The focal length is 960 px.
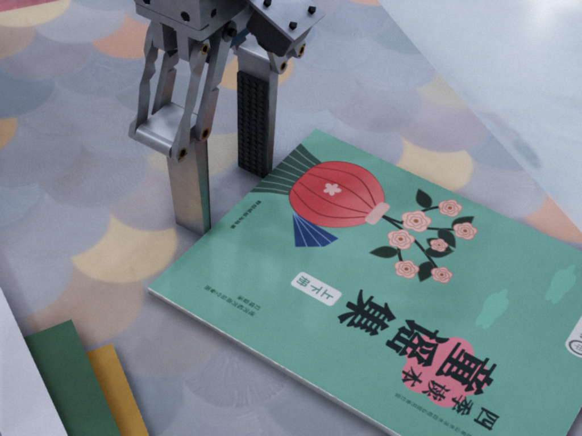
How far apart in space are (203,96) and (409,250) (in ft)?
0.498

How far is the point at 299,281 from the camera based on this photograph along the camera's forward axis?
52.5 cm

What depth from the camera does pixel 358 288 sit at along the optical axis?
0.524m

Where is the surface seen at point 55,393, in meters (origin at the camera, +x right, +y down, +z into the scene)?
(-0.113, 0.084, 0.462)

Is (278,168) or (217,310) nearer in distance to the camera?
(217,310)

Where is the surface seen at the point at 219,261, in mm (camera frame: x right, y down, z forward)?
(-39, 24, 532)

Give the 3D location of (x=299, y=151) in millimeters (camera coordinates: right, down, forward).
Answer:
(5, -41, 600)

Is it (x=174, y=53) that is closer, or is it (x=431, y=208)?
(x=174, y=53)

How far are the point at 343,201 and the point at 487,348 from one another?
12.7cm

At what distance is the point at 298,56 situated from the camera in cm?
54.1

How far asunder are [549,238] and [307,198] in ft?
0.467

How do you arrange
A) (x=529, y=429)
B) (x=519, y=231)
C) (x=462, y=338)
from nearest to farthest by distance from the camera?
(x=529, y=429) < (x=462, y=338) < (x=519, y=231)

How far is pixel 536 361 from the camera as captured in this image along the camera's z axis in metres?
0.494

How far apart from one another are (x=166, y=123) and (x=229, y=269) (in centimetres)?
9.2

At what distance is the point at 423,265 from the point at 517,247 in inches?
2.25

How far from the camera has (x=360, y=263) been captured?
537mm

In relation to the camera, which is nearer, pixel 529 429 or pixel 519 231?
pixel 529 429

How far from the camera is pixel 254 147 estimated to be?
571 millimetres

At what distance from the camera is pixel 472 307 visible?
0.517 meters

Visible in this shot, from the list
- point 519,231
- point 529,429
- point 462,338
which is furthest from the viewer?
point 519,231

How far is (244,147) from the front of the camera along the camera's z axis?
22.77 inches

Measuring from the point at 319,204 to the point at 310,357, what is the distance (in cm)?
11.2

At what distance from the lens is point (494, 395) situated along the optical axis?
478 mm
